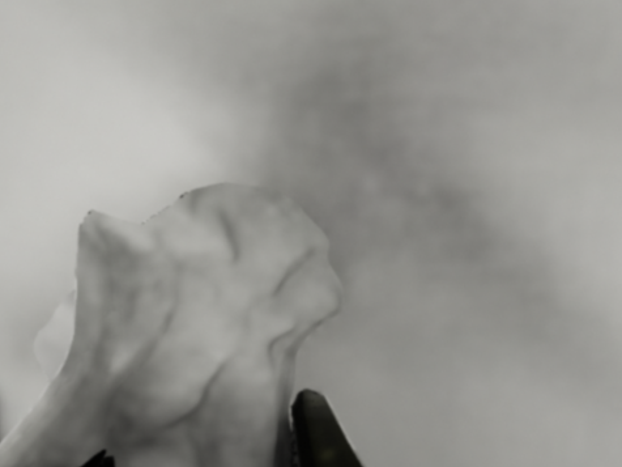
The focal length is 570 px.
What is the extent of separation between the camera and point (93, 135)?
0.131 meters

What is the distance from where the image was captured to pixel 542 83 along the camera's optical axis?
13.6 centimetres

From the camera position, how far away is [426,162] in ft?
0.451

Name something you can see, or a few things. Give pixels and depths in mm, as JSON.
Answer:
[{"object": "white crumpled tissue", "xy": [143, 386], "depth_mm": 79}]

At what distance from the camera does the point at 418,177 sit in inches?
5.43

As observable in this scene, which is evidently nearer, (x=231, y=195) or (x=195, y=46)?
(x=231, y=195)

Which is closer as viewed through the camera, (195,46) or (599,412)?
(195,46)

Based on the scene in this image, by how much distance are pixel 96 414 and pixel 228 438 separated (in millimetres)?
21

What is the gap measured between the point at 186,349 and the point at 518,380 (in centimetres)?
10.1

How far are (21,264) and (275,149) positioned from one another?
2.67 inches

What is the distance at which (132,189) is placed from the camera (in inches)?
5.27

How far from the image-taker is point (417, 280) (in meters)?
0.143

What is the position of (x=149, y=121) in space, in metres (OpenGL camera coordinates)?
(-0.037, 0.026, -0.131)

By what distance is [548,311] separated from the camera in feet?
0.482

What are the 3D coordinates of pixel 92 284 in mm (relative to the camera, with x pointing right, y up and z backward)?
(-25, -6, -65)

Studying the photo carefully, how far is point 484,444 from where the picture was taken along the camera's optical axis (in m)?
0.153

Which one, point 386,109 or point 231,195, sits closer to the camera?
point 231,195

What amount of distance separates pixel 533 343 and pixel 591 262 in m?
0.024
